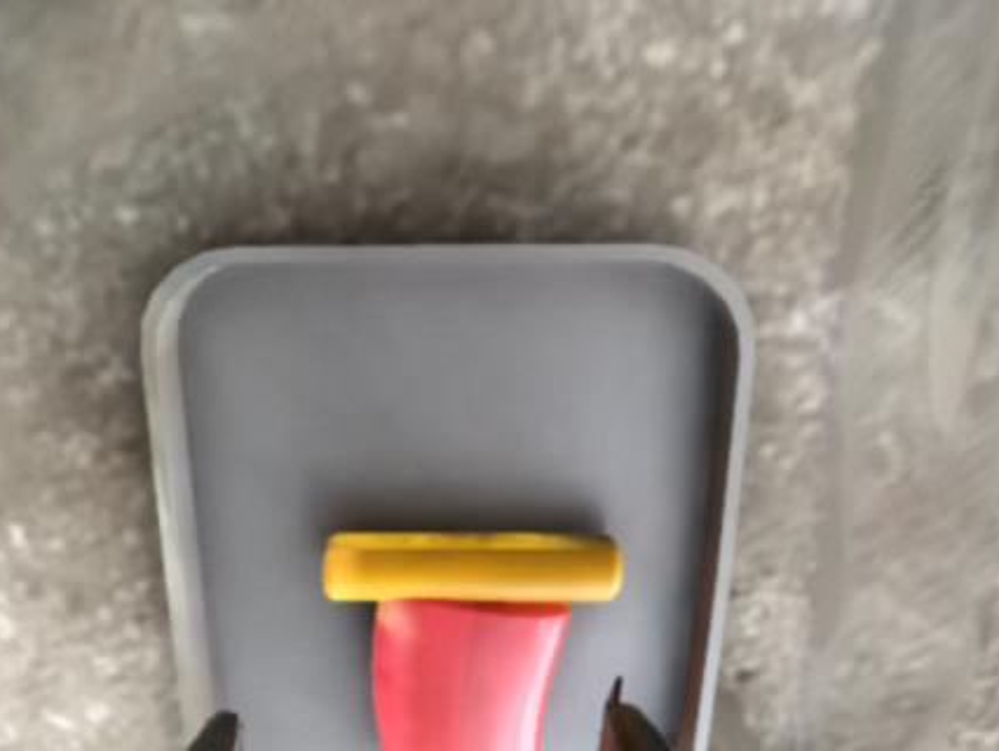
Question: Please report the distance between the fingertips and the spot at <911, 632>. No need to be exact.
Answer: 4 inches.

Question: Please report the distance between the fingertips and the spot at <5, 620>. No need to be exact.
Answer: 3 inches.

